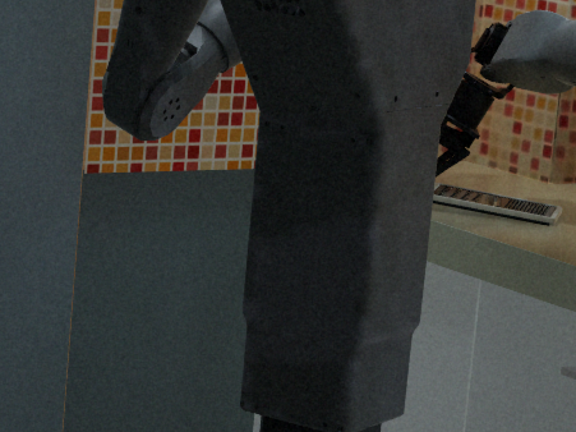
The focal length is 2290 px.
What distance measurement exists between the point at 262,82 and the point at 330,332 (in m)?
0.33

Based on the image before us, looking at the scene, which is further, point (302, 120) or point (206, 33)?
point (206, 33)

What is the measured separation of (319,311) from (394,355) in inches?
5.31

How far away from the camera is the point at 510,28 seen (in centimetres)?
331.5

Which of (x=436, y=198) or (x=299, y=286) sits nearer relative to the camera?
(x=299, y=286)

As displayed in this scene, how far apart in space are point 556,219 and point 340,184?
542mm

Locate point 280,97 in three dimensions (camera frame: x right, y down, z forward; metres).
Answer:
(-0.010, -0.148, 2.862)

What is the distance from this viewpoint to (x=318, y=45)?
275.0 centimetres

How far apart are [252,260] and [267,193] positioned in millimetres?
90

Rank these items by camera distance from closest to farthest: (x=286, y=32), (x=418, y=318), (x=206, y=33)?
(x=286, y=32)
(x=418, y=318)
(x=206, y=33)

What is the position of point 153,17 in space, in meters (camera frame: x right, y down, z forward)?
(-0.177, -0.262, 3.022)

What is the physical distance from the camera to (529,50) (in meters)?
3.23

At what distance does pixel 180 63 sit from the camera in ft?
10.44

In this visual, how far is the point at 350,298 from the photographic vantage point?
2861 millimetres

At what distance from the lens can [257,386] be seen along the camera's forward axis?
295.2cm

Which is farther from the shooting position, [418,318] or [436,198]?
[436,198]

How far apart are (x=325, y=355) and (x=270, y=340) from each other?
84 millimetres

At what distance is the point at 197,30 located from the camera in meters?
3.17

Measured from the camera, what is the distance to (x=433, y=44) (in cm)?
288.1

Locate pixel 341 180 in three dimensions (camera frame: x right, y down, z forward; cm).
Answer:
(6.7, -4.4, 285.0)

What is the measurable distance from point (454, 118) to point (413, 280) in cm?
48.2

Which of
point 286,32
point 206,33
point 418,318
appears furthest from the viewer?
point 206,33

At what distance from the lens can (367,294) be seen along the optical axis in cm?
285.4
